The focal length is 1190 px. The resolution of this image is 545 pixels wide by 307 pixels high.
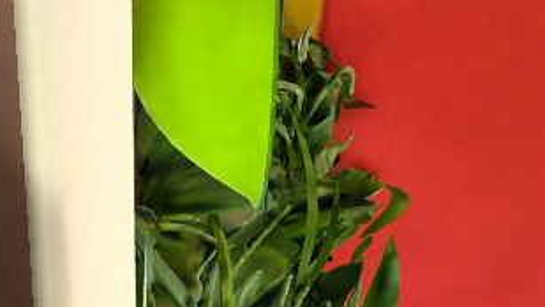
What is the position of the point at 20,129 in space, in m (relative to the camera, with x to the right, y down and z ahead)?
(-0.019, -0.002, 0.087)

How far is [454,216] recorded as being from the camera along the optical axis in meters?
0.83

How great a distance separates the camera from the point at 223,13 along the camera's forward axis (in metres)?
0.42

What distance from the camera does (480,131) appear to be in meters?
0.79

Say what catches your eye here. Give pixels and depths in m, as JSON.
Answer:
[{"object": "cutting board", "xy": [60, 143], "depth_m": 0.104}, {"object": "lime green bowl", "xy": [217, 59], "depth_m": 0.429}]

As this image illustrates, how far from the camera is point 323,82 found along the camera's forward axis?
70.0cm

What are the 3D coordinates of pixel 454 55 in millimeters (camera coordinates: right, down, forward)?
(110, -60, 751)

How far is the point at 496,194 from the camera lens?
818mm

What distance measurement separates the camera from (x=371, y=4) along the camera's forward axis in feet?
2.38

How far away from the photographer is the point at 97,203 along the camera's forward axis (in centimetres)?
16.0

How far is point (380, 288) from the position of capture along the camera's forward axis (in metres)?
0.72
